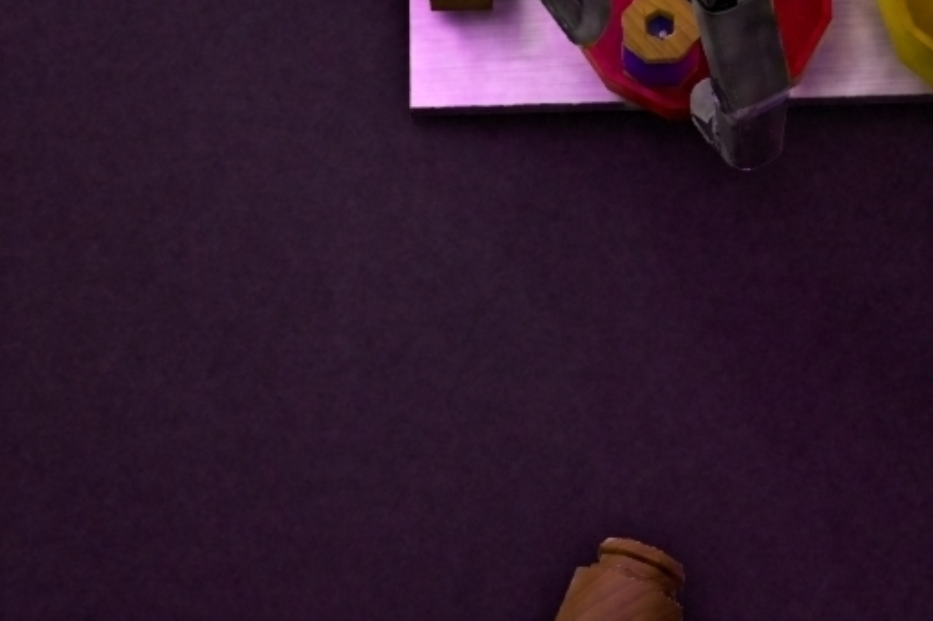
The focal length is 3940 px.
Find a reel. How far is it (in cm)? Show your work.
Position in the image: (671, 9)
Opposite edges: (621, 41), (698, 41)
Span in the image = 698 - 621 = 77 px
Actual span ~ 2.1 cm
Depth = focal length * actual span / span in the image = 3940 * 2.1 / 77 = 107.5 cm
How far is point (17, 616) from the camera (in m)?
1.065
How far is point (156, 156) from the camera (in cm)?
111.7
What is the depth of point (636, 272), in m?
1.099
